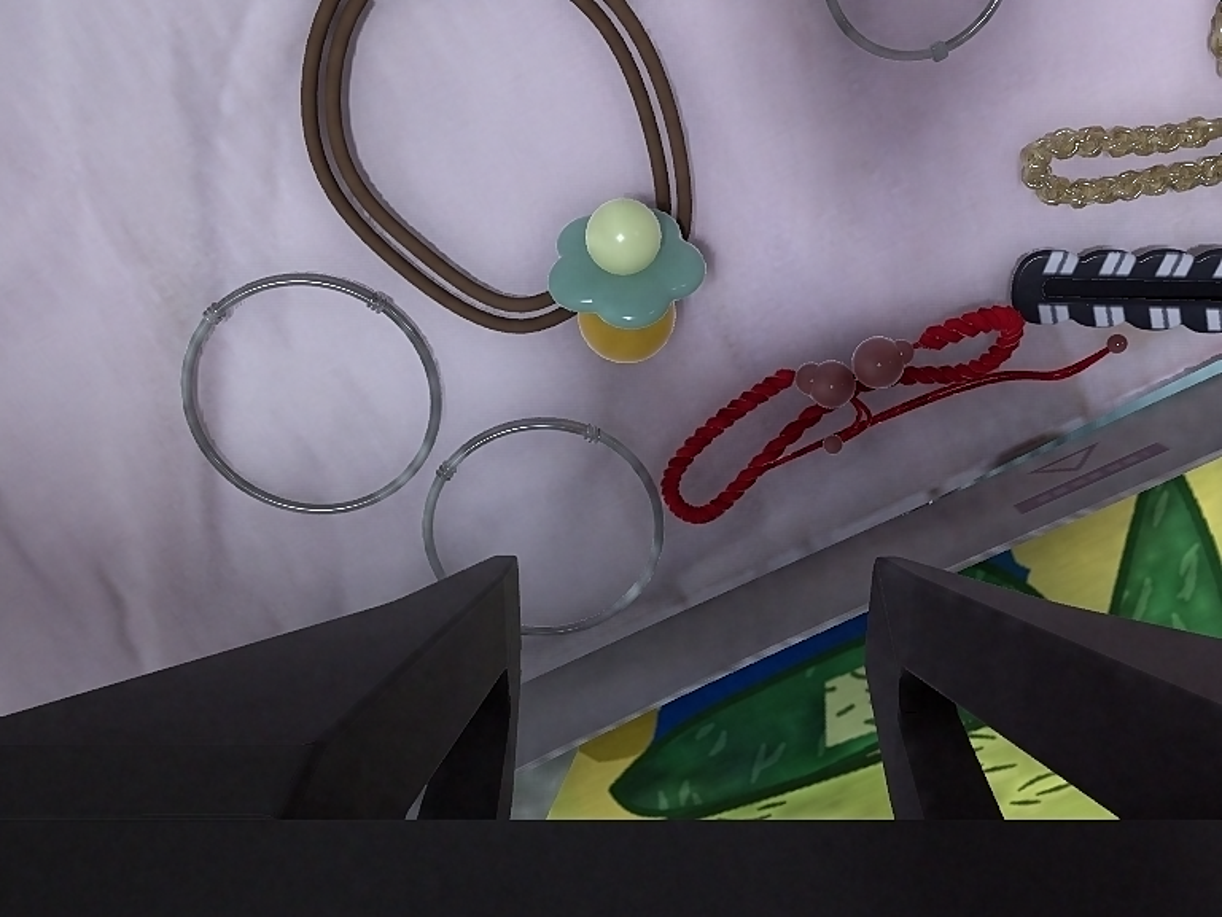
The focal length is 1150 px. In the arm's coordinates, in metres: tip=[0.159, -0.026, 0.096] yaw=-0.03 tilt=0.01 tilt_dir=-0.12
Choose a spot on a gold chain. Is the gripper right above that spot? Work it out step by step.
Gold chain: pixel (1160, 183)
Where the gripper would land: (658, 365)
Offset right in the picture ≈ 0.084 m
Offset up in the picture ≈ 0.033 m
Picture right, in the arm's axes = (cos(yaw), sin(yaw)) = (cos(-0.03), sin(-0.03)) = (1.000, -0.030)
Picture up, in the arm's axes = (-sin(yaw), cos(yaw)) = (0.030, 1.000)
Move = offset right × picture right + offset up × picture up = 0.084 × (1.000, -0.030) + 0.033 × (0.030, 1.000) = (0.085, 0.030) m
Goal = tip + move = (0.159, -0.026) + (0.085, 0.030) = (0.244, 0.004) m
Length of the move = √(0.085² + 0.030²) = 0.090 m
Lined up (within 0.02 m)? 0.090 ≥ 0.02, so no
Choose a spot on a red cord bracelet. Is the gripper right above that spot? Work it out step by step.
Red cord bracelet: pixel (831, 378)
Where the gripper would land: (658, 365)
Offset right in the picture ≈ 0.030 m
Offset up in the picture ≈ 0.000 m
Picture right, in the arm's axes = (cos(yaw), sin(yaw)) = (cos(-0.03), sin(-0.03)) = (1.000, -0.030)
Picture up, in the arm's axes = (-sin(yaw), cos(yaw)) = (0.030, 1.000)
Move = offset right × picture right + offset up × picture up = 0.030 × (1.000, -0.030) + 0.000 × (0.030, 1.000) = (0.030, -0.001) m
Goal = tip + move = (0.159, -0.026) + (0.030, -0.001) = (0.189, -0.027) m
Length of the move = √(0.030² + (-0.001)²) = 0.030 m
Lined up (within 0.02 m)? 0.030 ≥ 0.02, so no
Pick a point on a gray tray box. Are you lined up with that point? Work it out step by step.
Gray tray box: pixel (1031, 495)
Where the gripper would land: (658, 365)
Offset right in the picture ≈ 0.063 m
Offset up in the picture ≈ -0.016 m
Picture right, in the arm's axes = (cos(yaw), sin(yaw)) = (cos(-0.03), sin(-0.03)) = (1.000, -0.030)
Picture up, in the arm's axes = (-sin(yaw), cos(yaw)) = (0.030, 1.000)
Move = offset right × picture right + offset up × picture up = 0.063 × (1.000, -0.030) + (-0.016) × (0.030, 1.000) = (0.063, -0.018) m
Goal = tip + move = (0.159, -0.026) + (0.063, -0.018) = (0.222, -0.044) m
Length of the move = √(0.063² + (-0.018)²) = 0.066 m
Lined up (within 0.02 m)? 0.066 ≥ 0.02, so no
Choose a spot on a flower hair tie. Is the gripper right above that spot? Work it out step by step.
Flower hair tie: pixel (622, 263)
Where the gripper would land: (658, 365)
Offset right in the picture ≈ -0.007 m
Offset up in the picture ≈ 0.025 m
Picture right, in the arm's axes = (cos(yaw), sin(yaw)) = (cos(-0.03), sin(-0.03)) = (1.000, -0.030)
Picture up, in the arm's axes = (-sin(yaw), cos(yaw)) = (0.030, 1.000)
Move = offset right × picture right + offset up × picture up = -0.007 × (1.000, -0.030) + 0.025 × (0.030, 1.000) = (-0.006, 0.025) m
Goal = tip + move = (0.159, -0.026) + (-0.006, 0.025) = (0.153, -0.001) m
Length of the move = √((-0.006)² + 0.025²) = 0.026 m
Lined up (within 0.02 m)? 0.026 ≥ 0.02, so no
